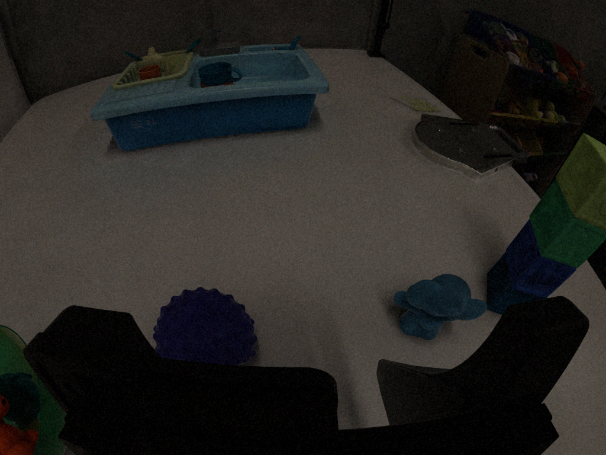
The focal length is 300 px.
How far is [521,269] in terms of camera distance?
0.243 meters

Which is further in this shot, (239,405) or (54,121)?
(54,121)

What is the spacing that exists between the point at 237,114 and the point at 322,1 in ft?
2.060

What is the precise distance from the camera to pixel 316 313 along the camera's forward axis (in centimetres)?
28.9

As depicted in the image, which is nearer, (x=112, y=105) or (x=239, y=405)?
(x=239, y=405)

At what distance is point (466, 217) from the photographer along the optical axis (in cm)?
39.0

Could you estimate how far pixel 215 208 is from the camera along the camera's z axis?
37.4 centimetres

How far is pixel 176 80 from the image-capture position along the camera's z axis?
0.422 metres

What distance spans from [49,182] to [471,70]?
1258 millimetres

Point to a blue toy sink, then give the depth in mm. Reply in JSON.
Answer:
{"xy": [257, 74], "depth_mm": 564}

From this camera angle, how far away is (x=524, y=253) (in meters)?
0.243

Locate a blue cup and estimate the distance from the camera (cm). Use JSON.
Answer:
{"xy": [212, 77], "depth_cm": 42.2}

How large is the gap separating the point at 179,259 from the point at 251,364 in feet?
0.699

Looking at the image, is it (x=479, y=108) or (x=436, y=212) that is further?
(x=479, y=108)

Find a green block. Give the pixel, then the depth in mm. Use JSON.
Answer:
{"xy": [551, 239], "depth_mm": 199}

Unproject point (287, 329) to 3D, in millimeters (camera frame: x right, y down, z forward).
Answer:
(-14, 98, 276)

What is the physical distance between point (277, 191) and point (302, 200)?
37 millimetres

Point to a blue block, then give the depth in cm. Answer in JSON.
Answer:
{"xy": [533, 279], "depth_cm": 23.2}

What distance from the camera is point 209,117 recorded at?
44.0cm

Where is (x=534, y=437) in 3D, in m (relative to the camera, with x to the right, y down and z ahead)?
(0.035, 0.032, 0.028)

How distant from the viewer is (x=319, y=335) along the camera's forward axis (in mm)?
274
